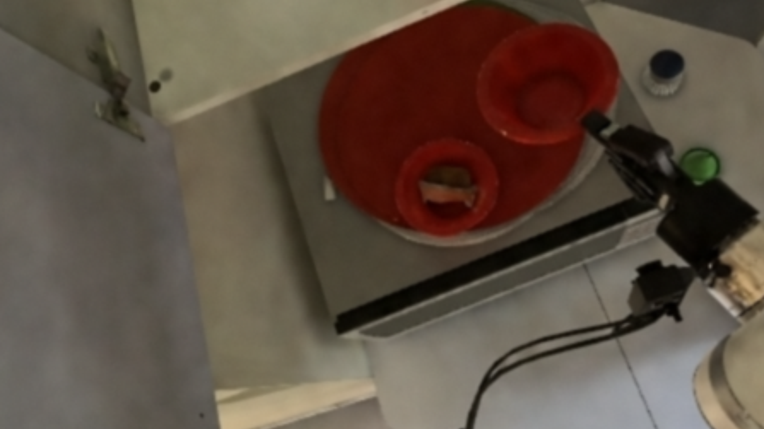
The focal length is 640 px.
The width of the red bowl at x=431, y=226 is 148 millimeters.
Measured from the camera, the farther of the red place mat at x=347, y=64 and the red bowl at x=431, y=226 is the red place mat.
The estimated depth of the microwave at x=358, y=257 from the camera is 995 millimeters.
